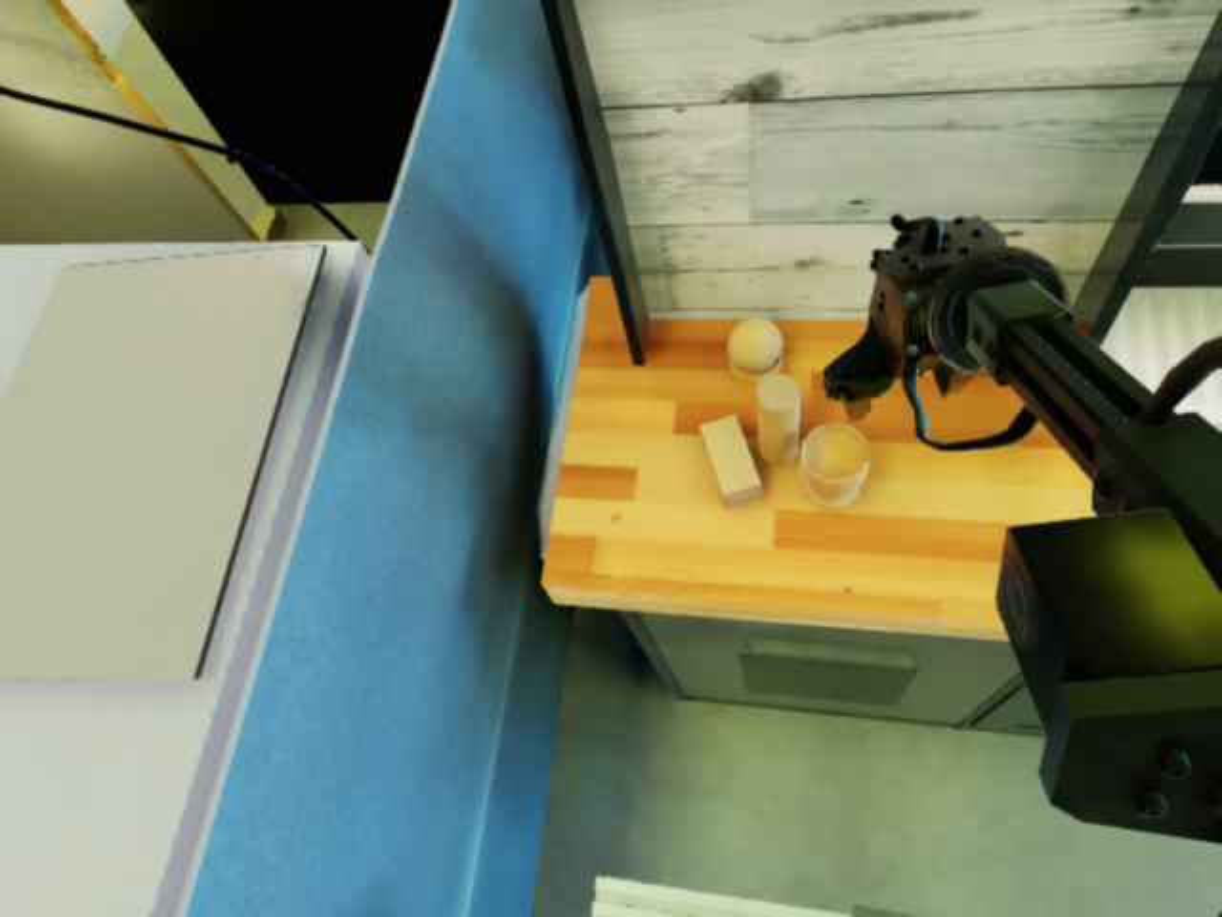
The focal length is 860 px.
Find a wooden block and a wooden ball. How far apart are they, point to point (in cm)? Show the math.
Wooden block: at (739, 470), depth ≈ 63.4 cm
Wooden ball: at (753, 335), depth ≈ 65.9 cm
Offset in the image plane ≈ 10.4 cm
Depth offset = 65.9 - 63.4 = 2.5 cm
Distance = sqrt(offset in the image plane^2 + depth offset^2) = sqrt(10.4^2 + 2.5^2) = 10.7 cm
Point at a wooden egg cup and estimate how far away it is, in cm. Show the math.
Pixel: (842, 444)
Opposite edges: (800, 467), (868, 467)
Apparent span = 868 - 800 = 68 px
Real span ≈ 4.6 cm
Depth = focal length * real span / apparent span = 860 * 4.6 / 68 = 58.2 cm
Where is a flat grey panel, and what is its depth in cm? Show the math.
Pixel: (134, 350)
Opposite edges: (59, 677), (185, 256)
Apparent span = sqrt((185 - 59)^2 + (677 - 256)^2) = 439 px
Real span ≈ 29.6 cm
Depth = focal length * real span / apparent span = 860 * 29.6 / 439 = 58.0 cm
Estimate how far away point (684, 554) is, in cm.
64.6
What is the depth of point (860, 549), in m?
0.624
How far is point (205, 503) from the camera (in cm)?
52.7
